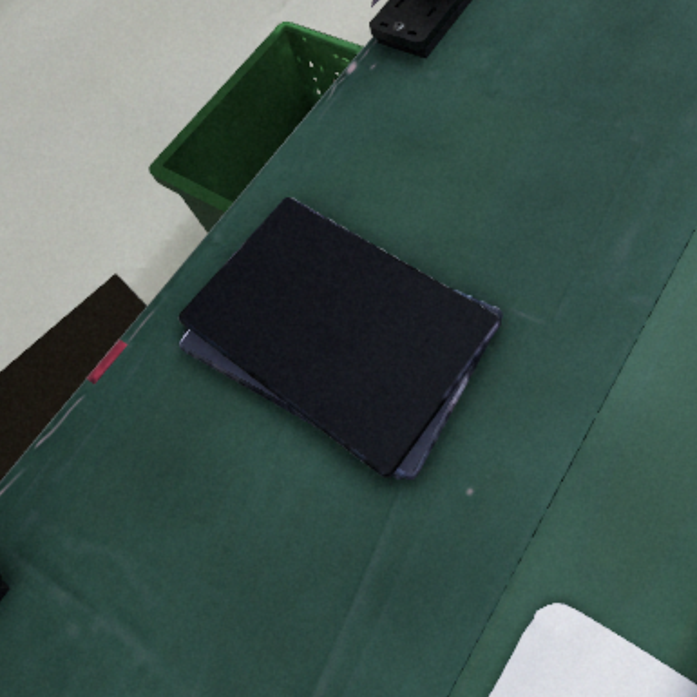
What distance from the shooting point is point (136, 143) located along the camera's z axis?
1649 mm

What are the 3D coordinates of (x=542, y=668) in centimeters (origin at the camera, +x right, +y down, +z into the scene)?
(12.5, 20.5, 37.8)

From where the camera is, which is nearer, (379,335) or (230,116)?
(379,335)

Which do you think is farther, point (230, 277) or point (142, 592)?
point (230, 277)

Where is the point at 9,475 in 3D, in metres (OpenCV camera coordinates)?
(-0.288, 0.107, 0.502)

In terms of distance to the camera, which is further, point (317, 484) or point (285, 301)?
point (285, 301)

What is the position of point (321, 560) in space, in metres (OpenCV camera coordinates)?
(-0.020, 0.153, 0.427)

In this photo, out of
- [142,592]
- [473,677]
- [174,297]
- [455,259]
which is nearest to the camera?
[473,677]

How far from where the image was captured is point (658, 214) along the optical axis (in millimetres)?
479

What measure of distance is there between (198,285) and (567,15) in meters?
0.48

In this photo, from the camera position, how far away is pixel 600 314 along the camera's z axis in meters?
0.46

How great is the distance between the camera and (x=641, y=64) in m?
0.54

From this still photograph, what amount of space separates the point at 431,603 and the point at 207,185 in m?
0.90

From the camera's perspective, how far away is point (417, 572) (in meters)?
0.41

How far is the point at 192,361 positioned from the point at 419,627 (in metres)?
0.28

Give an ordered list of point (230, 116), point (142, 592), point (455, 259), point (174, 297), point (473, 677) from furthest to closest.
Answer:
point (230, 116) > point (174, 297) > point (455, 259) > point (142, 592) > point (473, 677)

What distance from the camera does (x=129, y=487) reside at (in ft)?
1.56

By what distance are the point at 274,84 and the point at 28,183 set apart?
0.97m

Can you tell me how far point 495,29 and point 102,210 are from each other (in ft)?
4.21

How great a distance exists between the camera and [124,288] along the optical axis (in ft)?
3.02

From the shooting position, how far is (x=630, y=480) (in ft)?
1.35

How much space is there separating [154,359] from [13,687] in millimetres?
259

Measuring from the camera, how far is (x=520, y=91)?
0.56 metres
